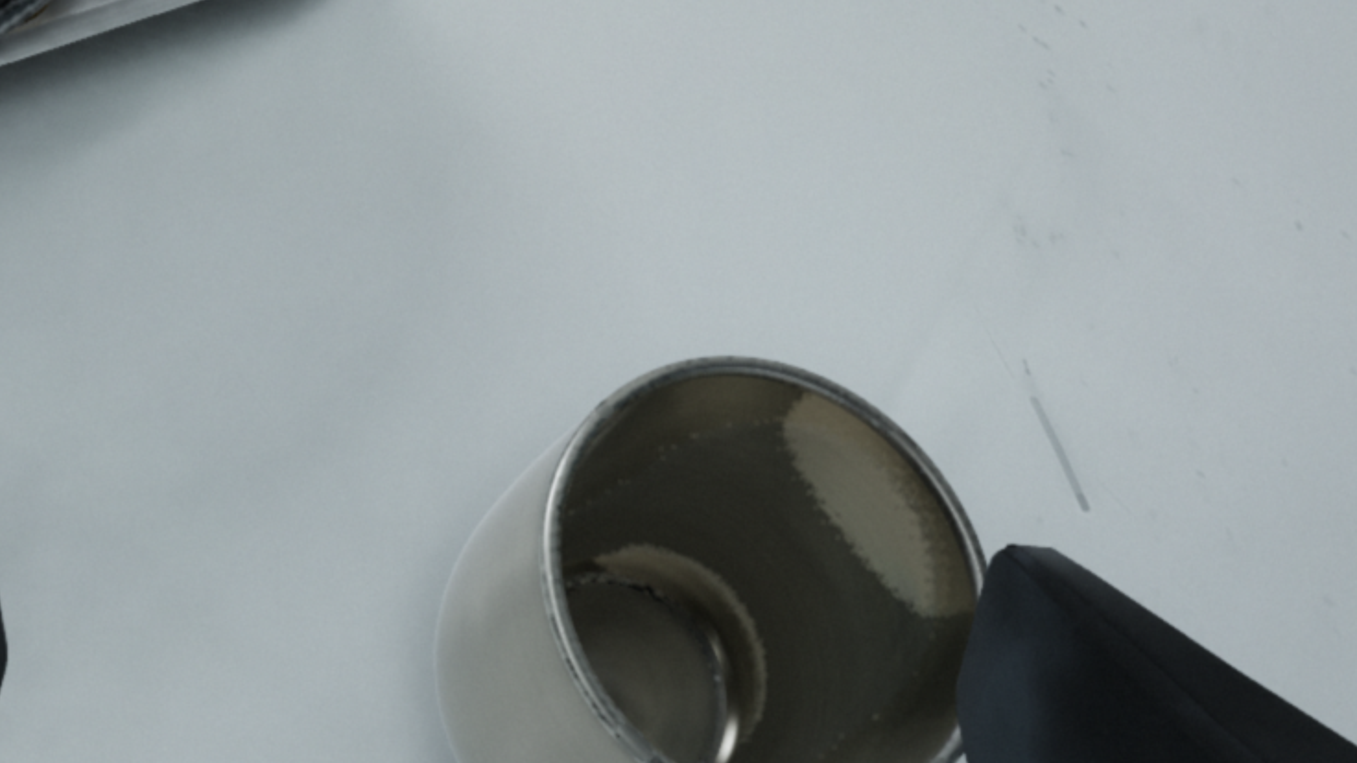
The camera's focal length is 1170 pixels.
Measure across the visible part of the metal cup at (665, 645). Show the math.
Actual size ≈ 8.4 cm
Edge pixels: (453, 752), (958, 500)
Apparent size = √((958 - 453)² + (752 - 500)²) = 564 px
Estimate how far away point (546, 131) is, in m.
0.281
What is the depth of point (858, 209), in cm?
29.8
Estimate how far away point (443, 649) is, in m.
0.185
